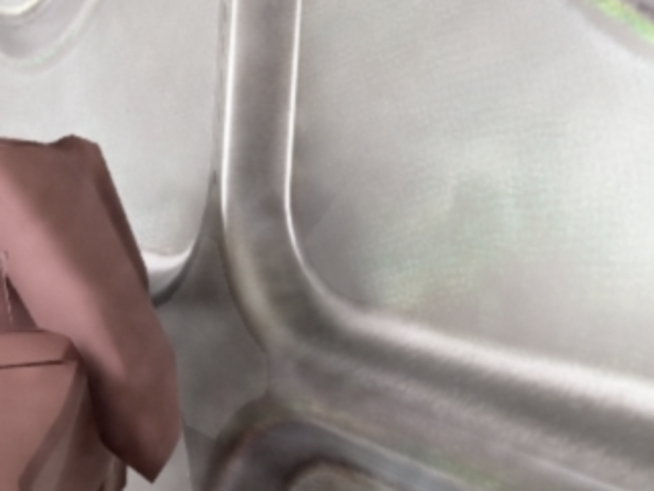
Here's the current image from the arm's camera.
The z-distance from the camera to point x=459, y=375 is 148 mm.
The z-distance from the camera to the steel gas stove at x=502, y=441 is 135 mm.
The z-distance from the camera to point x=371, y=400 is 154 mm.
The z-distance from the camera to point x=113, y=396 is 165 mm.
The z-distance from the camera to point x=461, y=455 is 141 mm.
